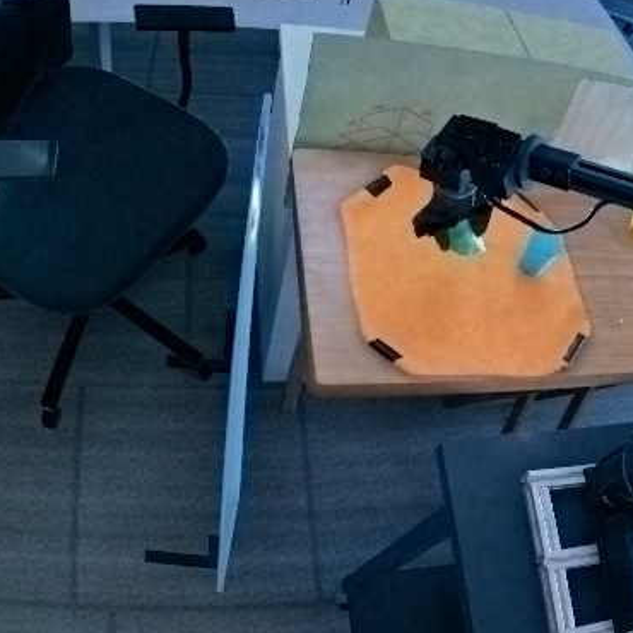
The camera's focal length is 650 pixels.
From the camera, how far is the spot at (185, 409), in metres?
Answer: 1.43 metres
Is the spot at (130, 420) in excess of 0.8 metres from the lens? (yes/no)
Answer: yes
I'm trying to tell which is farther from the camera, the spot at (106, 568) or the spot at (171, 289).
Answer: the spot at (171, 289)
